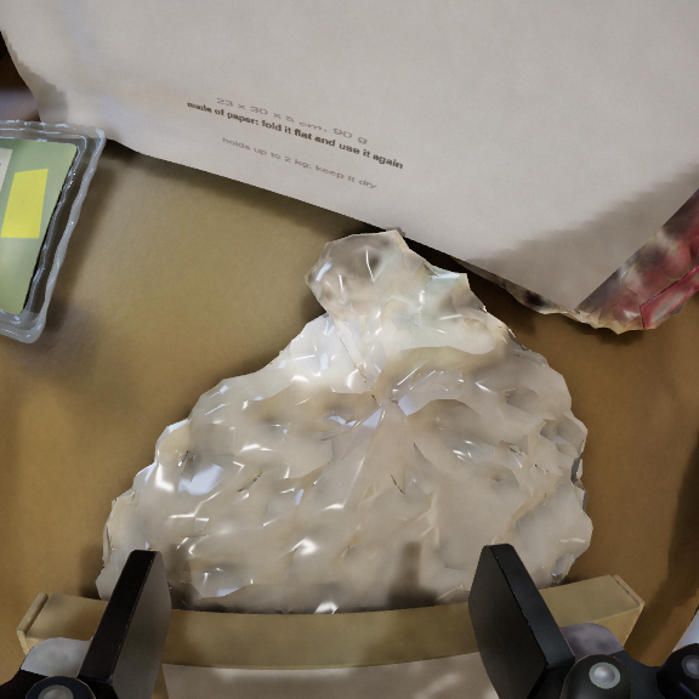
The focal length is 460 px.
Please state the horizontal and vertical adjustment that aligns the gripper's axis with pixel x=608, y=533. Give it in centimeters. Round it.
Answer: Right: 14 cm; down: 5 cm
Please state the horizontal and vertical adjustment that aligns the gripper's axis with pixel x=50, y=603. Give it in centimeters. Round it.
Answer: Left: 9 cm; down: 4 cm
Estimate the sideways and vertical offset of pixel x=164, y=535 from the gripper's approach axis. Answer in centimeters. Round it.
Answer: Left: 5 cm; down: 2 cm
